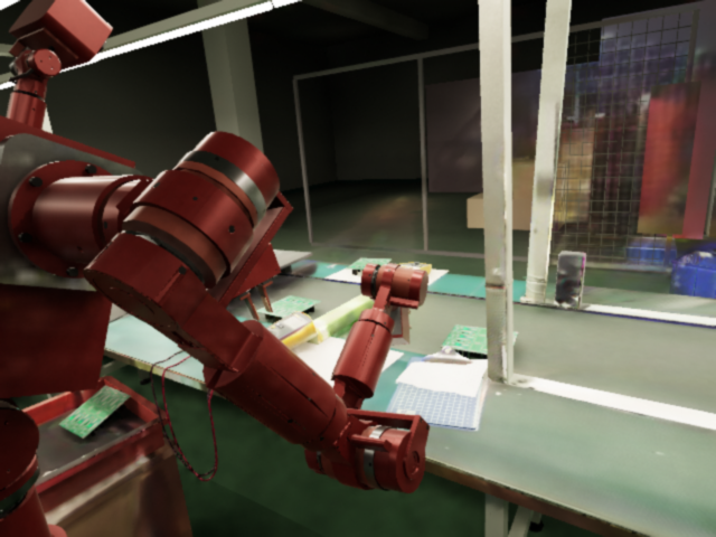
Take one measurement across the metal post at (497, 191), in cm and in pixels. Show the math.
Actual span ≈ 5.4 cm
Opposite edges: (483, 192), (512, 191)
Span in pixels = √((512 − 483)² + (192 − 191)²) = 29 px
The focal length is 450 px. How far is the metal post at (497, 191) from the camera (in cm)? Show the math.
Distance from the camera = focal length × actual span ÷ span in pixels = 450 × 5.4 ÷ 29 = 83.8 cm
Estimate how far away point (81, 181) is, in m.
0.443
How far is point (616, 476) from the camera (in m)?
0.630
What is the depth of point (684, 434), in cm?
70.2
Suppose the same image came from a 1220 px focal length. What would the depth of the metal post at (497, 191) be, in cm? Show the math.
Distance from the camera = focal length × actual span ÷ span in pixels = 1220 × 5.4 ÷ 29 = 227.2 cm
